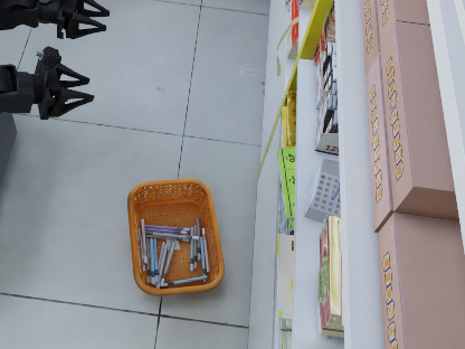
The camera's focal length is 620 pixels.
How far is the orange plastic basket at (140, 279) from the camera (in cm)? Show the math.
Physical size ~ 25.0 cm
Edge pixels: (130, 240), (218, 232)
Size in pixels = sqrt((218 - 130)**2 + (240 - 232)**2) = 88 px
Distance from the camera = focal length * physical size / size in pixels = 620 * 25.0 / 88 = 176.1 cm
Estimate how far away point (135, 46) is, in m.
2.256
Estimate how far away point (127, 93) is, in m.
2.136
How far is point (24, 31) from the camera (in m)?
2.262
